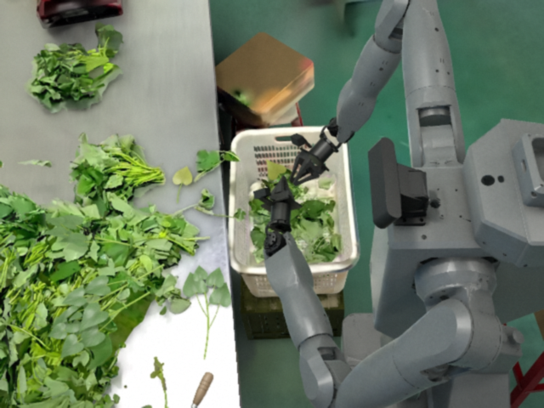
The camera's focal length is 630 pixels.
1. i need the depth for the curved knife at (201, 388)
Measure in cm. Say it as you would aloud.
One hundred sixty-two centimetres
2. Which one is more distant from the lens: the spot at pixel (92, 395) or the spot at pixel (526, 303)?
The spot at pixel (92, 395)
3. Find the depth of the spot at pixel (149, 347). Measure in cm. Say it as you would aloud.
One hundred seventy-one centimetres
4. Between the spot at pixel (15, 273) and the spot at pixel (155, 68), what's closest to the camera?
The spot at pixel (15, 273)
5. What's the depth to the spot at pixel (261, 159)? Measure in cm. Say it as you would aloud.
Two hundred forty-nine centimetres
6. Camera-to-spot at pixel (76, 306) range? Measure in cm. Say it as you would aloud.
One hundred sixty-four centimetres
